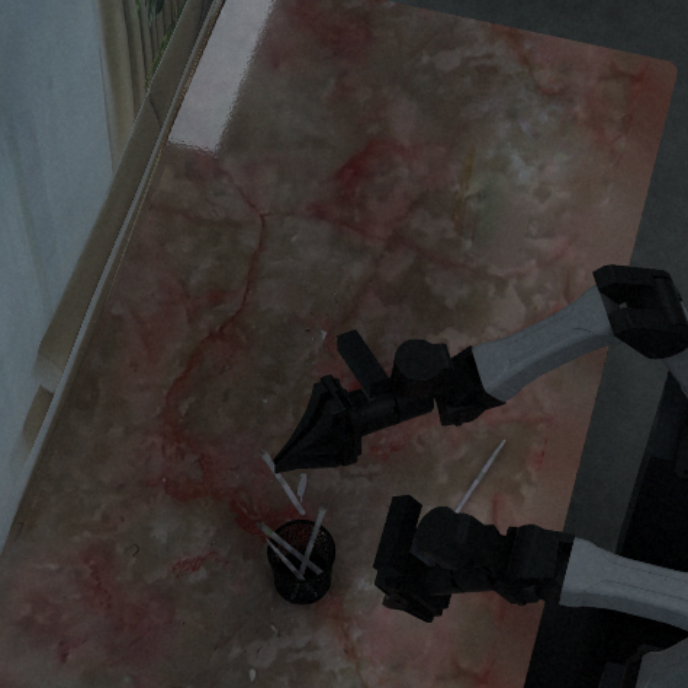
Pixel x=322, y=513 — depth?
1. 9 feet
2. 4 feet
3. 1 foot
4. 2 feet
1. 9 feet
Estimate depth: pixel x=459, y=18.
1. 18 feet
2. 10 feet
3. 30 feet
2. 10 feet
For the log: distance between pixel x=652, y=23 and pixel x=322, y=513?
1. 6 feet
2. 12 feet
1. 6 feet
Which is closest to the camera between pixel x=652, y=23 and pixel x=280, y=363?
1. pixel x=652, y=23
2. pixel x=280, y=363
2. pixel x=280, y=363
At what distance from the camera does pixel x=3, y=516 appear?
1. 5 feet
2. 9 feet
2. 9 feet
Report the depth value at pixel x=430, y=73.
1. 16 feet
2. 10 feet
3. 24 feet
2. 10 feet
